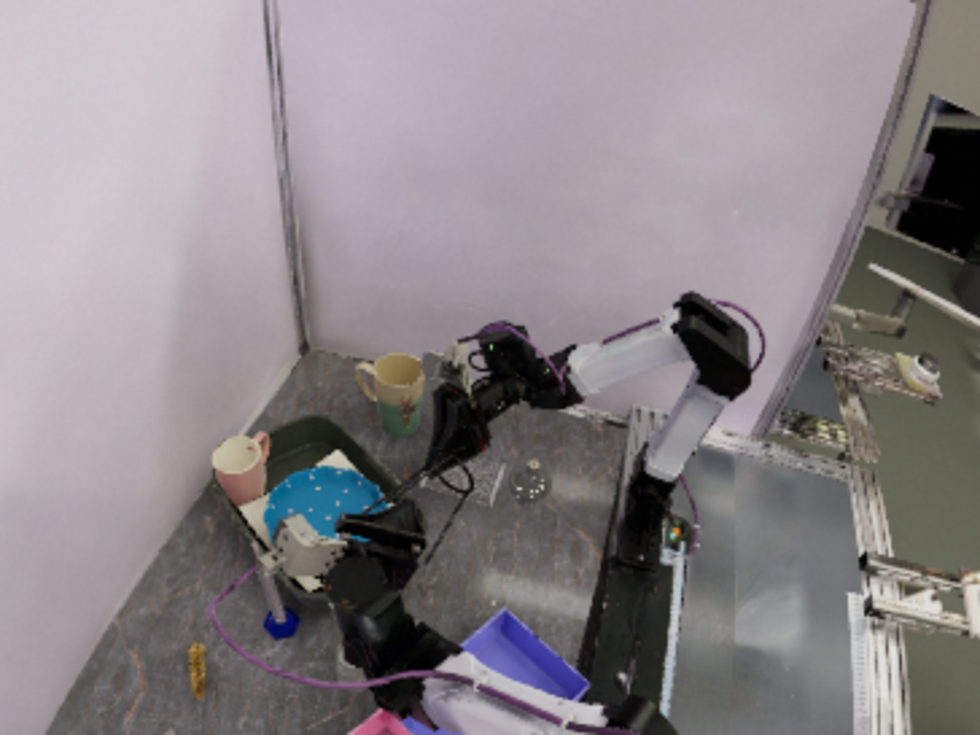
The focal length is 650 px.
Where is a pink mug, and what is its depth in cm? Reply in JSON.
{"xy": [238, 461], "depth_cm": 109.8}
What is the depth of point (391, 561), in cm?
68.2
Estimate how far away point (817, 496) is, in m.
1.103
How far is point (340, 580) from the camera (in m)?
0.575
